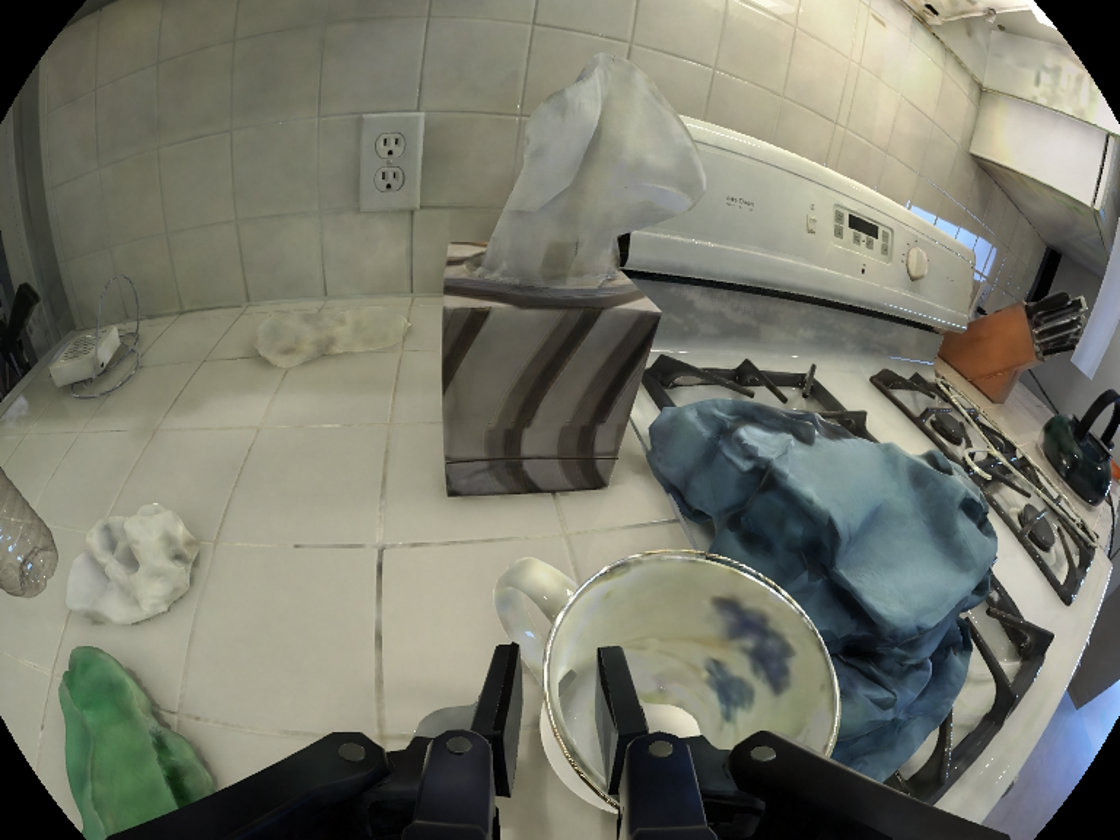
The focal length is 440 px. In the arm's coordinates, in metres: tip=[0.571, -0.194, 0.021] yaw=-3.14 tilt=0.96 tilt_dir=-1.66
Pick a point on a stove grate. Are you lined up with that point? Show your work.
Stove grate: pixel (1004, 608)
Going straight down, the gripper lands at: (557, 677)
Error right in the image ≈ 0.421 m
Error up in the image ≈ 0.028 m
Image right, in the arm's axes = (cos(yaw), sin(yaw)) = (cos(-3.14), sin(-3.14)) = (-1.000, -0.002)
Image up, in the arm's axes = (-sin(yaw), cos(yaw)) = (0.002, -1.000)
Move = error right · image right + error up · image up = 0.421 · (-1.000, -0.002) + 0.028 · (0.002, -1.000) = (-0.421, -0.029) m
New position = tip + move = (0.571, -0.194) + (-0.421, -0.029) = (0.150, -0.223) m
Distance to move = √((-0.421)² + (-0.029)²) = 0.422 m
Lined up (within 0.02 m)? 0.422 ≥ 0.02, so no
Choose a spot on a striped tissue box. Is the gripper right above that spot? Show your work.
Striped tissue box: pixel (560, 352)
Going straight down, the gripper lands at: (557, 677)
Error right in the image ≈ -0.002 m
Error up in the image ≈ 0.152 m
Image right, in the arm's axes = (cos(yaw), sin(yaw)) = (cos(-3.14), sin(-3.14)) = (-1.000, -0.002)
Image up, in the arm's axes = (-sin(yaw), cos(yaw)) = (0.002, -1.000)
Move = error right · image right + error up · image up = -0.002 · (-1.000, -0.002) + 0.152 · (0.002, -1.000) = (0.002, -0.152) m
New position = tip + move = (0.571, -0.194) + (0.002, -0.152) = (0.573, -0.346) m
Distance to move = √(0.002² + (-0.152)²) = 0.152 m
Lined up (within 0.02 m)? 0.152 ≥ 0.02, so no
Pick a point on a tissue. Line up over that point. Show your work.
Tissue: pixel (595, 146)
Going straight down, the gripper lands at: (557, 677)
Error right in the image ≈ 0.000 m
Error up in the image ≈ 0.170 m
Image right, in the arm's axes = (cos(yaw), sin(yaw)) = (cos(-3.14), sin(-3.14)) = (-1.000, -0.002)
Image up, in the arm's axes = (-sin(yaw), cos(yaw)) = (0.002, -1.000)
Move = error right · image right + error up · image up = 0.000 · (-1.000, -0.002) + 0.170 · (0.002, -1.000) = (0.000, -0.170) m
New position = tip + move = (0.571, -0.194) + (0.000, -0.170) = (0.571, -0.364) m
Distance to move = √(0.000² + (-0.170)²) = 0.170 m
Lined up before the move (within 0.02 m)? 0.170 ≥ 0.02, so no
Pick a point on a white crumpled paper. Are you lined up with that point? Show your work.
White crumpled paper: pixel (133, 557)
Going straight down, the gripper lands at: (557, 677)
Error right in the image ≈ -0.250 m
Error up in the image ≈ 0.036 m
Image right, in the arm's axes = (cos(yaw), sin(yaw)) = (cos(-3.14), sin(-3.14)) = (-1.000, -0.002)
Image up, in the arm's axes = (-sin(yaw), cos(yaw)) = (0.002, -1.000)
Move = error right · image right + error up · image up = -0.250 · (-1.000, -0.002) + 0.036 · (0.002, -1.000) = (0.250, -0.035) m
New position = tip + move = (0.571, -0.194) + (0.250, -0.035) = (0.821, -0.229) m
Distance to move = √(0.250² + (-0.035)²) = 0.252 m
Lined up (within 0.02 m)? 0.252 ≥ 0.02, so no
